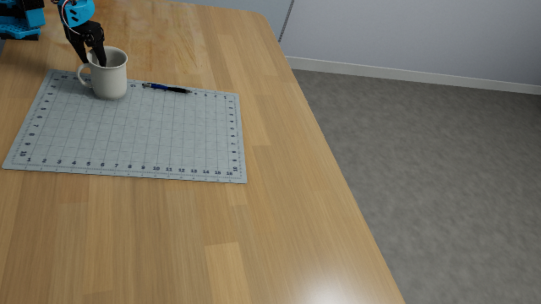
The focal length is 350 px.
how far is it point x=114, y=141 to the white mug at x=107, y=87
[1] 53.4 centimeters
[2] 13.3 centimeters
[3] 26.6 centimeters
2
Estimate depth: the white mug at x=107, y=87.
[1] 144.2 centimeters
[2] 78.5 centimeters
2
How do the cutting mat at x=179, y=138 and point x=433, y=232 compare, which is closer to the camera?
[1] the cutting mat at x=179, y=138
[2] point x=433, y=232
1
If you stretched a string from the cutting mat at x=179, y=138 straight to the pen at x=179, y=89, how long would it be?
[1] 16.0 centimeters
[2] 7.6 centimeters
1
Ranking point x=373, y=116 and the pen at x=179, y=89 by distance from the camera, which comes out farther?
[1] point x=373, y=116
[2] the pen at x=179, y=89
1
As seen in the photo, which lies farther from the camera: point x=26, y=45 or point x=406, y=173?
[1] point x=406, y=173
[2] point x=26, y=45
1
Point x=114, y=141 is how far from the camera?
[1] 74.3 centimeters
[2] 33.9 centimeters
1
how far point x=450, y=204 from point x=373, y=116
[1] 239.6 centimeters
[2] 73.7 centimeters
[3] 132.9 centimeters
2
